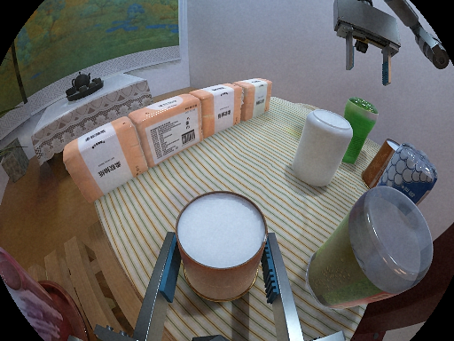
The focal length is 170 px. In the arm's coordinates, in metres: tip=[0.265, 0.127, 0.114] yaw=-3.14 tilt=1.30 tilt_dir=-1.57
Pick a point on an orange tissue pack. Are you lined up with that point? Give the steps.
Orange tissue pack: at (88, 155)
Where the gripper would land, going straight down: (221, 264)
Gap right in the picture ≈ -0.172 m
Gap up in the picture ≈ 0.084 m
Picture right, in the arm's axes = (cos(yaw), sin(yaw)) = (cos(-3.14), sin(-3.14)) = (-1.000, -0.002)
Picture up, in the arm's axes = (-sin(yaw), cos(yaw)) = (0.002, -1.000)
Move = gap right * picture right + gap up * picture up = -0.172 * (-1.000, -0.002) + 0.084 * (0.002, -1.000) = (0.172, -0.084) m
New position = tip + move = (0.265, 0.127) + (0.172, -0.084) = (0.437, 0.043) m
Length of the move = sqrt(0.172^2 + (-0.084)^2) = 0.191 m
Lined up (within 0.02 m)? 0.191 >= 0.02, so no
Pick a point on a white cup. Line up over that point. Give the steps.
White cup: at (323, 159)
Where the gripper would land, going straight down: (221, 264)
Gap right in the picture ≈ 0.134 m
Gap up in the picture ≈ 0.112 m
Picture right, in the arm's axes = (cos(yaw), sin(yaw)) = (cos(-3.14), sin(-3.14)) = (-1.000, -0.002)
Picture up, in the arm's axes = (-sin(yaw), cos(yaw)) = (0.002, -1.000)
Move = gap right * picture right + gap up * picture up = 0.134 * (-1.000, -0.002) + 0.112 * (0.002, -1.000) = (-0.134, -0.112) m
New position = tip + move = (0.265, 0.127) + (-0.134, -0.112) = (0.131, 0.015) m
Length of the move = sqrt((-0.134)^2 + (-0.112)^2) = 0.175 m
Lined up already (within 0.02 m)? 0.175 >= 0.02, so no
